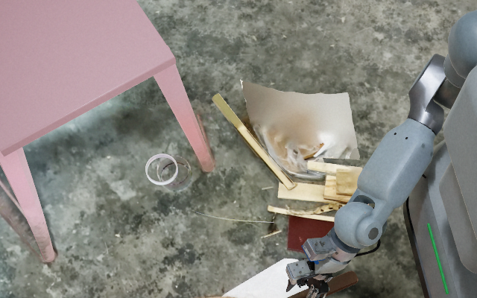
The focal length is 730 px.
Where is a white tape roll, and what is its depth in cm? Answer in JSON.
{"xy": [150, 160], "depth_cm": 192.1}
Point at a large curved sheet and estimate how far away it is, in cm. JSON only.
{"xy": [288, 127], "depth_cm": 192.0}
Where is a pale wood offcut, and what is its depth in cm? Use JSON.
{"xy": [326, 170], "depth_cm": 189.0}
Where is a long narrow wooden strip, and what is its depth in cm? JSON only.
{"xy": [266, 160], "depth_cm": 189.9}
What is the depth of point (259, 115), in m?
1.969
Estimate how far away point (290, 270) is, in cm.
159.9
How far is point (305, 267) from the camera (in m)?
1.602
